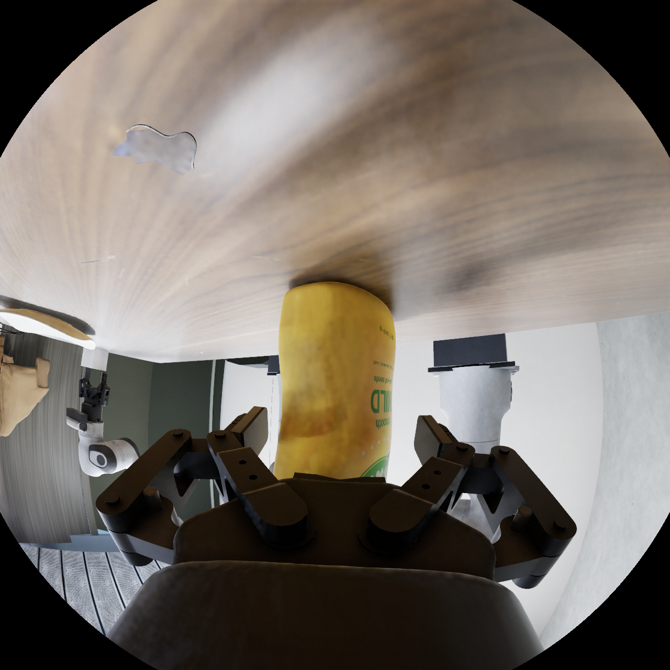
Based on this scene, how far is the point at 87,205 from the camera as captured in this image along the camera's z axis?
0.199 ft

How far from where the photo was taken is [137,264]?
0.113 meters

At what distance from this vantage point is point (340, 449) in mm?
113

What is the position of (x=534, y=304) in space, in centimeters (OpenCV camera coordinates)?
(13.3, -2.0, 13.8)

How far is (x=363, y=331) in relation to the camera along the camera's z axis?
5.17 inches

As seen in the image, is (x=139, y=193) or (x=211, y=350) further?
(x=211, y=350)

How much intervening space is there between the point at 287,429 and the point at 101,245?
5.42 inches

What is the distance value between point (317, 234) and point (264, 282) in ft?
0.184

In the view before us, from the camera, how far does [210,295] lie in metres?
0.160

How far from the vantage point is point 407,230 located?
0.288ft

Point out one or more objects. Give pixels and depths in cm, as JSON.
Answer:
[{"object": "yellow mustard bottle", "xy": [341, 418], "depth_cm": 11.8}, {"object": "white cube", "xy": [97, 357], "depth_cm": 55.3}, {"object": "white plate", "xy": [56, 327], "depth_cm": 20.4}]

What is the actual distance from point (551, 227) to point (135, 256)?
18.9 cm

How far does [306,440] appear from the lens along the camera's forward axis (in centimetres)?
11.7

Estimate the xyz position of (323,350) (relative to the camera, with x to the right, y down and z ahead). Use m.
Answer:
(-0.005, 0.007, 0.119)

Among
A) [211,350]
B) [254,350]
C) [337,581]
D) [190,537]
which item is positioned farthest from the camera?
[211,350]

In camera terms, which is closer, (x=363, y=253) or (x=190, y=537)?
(x=190, y=537)

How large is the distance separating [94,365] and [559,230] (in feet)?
3.086

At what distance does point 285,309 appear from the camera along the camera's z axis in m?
0.134
